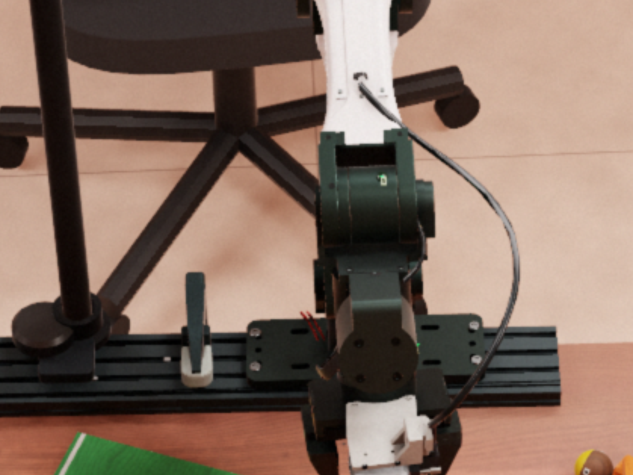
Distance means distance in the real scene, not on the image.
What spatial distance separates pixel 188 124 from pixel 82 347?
1415 mm

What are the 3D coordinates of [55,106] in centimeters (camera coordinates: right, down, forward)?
(-20.5, -10.3, 261.5)

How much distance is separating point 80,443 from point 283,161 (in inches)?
55.92

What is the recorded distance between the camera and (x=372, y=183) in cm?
239.3

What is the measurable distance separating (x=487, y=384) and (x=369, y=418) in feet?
1.19

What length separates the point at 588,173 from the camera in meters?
4.30

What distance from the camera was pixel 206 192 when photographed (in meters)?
4.14

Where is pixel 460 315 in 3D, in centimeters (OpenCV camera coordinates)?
(12.2, 6.6, 281.9)

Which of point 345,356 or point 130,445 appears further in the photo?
point 130,445

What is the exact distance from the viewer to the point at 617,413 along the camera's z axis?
2.78 m

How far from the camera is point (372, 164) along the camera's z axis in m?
2.43

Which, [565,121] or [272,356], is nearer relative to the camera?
[272,356]

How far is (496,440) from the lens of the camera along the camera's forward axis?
2759 millimetres

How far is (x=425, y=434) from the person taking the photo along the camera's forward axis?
2.39 m

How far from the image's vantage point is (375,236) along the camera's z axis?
7.874 ft

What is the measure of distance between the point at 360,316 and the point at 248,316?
5.874 feet

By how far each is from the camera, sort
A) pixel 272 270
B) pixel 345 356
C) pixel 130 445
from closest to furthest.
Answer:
pixel 345 356 → pixel 130 445 → pixel 272 270

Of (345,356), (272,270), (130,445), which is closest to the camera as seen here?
(345,356)

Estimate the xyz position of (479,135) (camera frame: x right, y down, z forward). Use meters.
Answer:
(0.214, -0.134, 4.351)

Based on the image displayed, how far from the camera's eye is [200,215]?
13.970 feet

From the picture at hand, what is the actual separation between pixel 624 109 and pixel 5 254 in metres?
0.84

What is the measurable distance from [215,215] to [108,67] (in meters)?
0.48

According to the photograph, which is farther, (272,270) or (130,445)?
(272,270)
